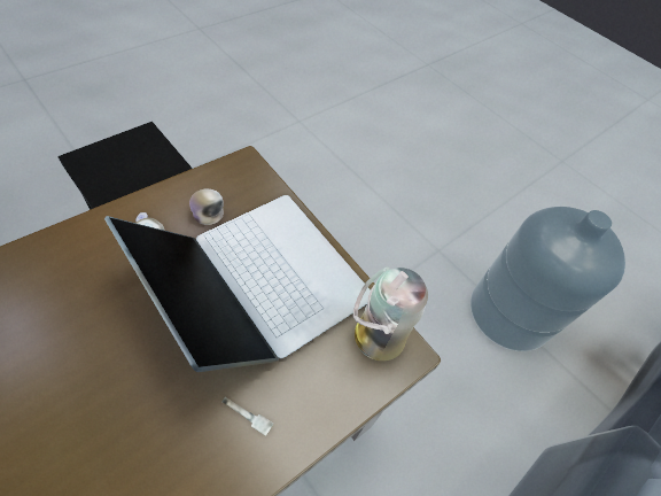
Of the silver laptop at (x=250, y=315) and the big water jug at (x=543, y=261), is the latter farther from the camera?
Options: Yes | No
Answer: Yes
Farther one, the point at (x=513, y=307) or the point at (x=186, y=270)?
Options: the point at (x=186, y=270) | the point at (x=513, y=307)
Answer: the point at (x=513, y=307)
How far into the scene is the point at (x=262, y=224), counting from the camera?
Options: 98.6 centimetres | 44.9 centimetres | 216.6 centimetres | 476.0 centimetres
Answer: 98.6 centimetres
